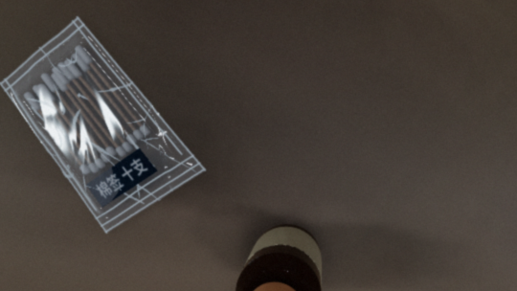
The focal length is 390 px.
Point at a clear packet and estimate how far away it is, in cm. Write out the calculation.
Location: (72, 104)
Opposite edges: (33, 52), (156, 201)
Size in pixels = √((156 − 33)² + (201 − 52)²) = 193 px
Actual size ≈ 11.7 cm
Distance = focal length × actual size / size in pixels = 390 × 11.7 / 193 = 23.6 cm
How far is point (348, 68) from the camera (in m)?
0.24
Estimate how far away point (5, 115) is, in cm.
25.0
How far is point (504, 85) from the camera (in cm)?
24.3
